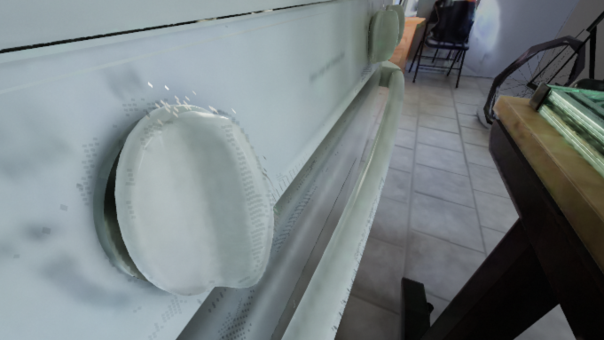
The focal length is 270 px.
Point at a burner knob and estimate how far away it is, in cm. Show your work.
Position in the image: (178, 162)
Edges: (100, 168), (275, 228)
Size in pixels = sqrt((275 - 100)^2 + (228 - 168)^2) = 185 px
Real size: about 4.5 cm
Depth = focal length * real size / size in pixels = 270 * 4.5 / 185 = 6.6 cm
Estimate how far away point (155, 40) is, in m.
0.074
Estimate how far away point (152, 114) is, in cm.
6.3
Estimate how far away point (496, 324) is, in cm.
44.2
